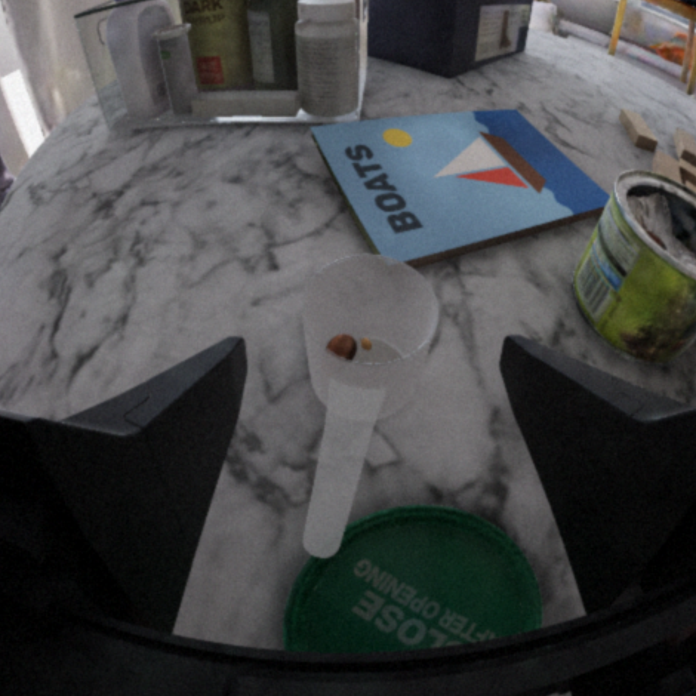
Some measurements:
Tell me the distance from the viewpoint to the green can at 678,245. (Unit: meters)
0.174
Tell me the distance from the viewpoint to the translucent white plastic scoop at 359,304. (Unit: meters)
0.171
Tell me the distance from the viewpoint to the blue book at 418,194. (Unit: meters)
0.233
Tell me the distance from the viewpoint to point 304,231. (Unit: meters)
0.227
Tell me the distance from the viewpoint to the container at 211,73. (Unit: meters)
0.263
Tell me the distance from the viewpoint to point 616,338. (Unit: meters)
0.176
